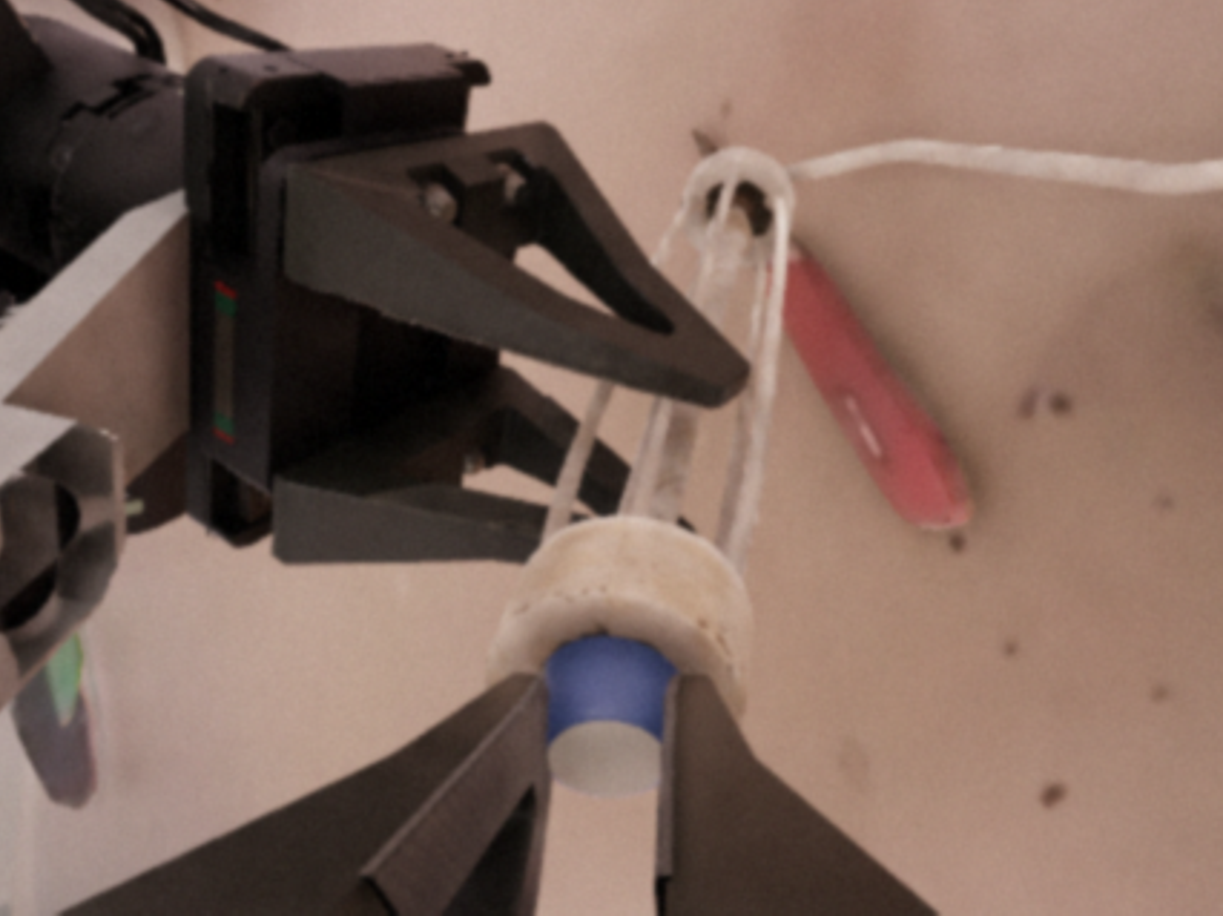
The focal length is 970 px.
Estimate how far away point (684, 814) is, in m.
0.077
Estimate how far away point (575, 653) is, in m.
0.127
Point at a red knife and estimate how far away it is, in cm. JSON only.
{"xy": [811, 323], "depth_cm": 40.3}
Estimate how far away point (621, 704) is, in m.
0.120
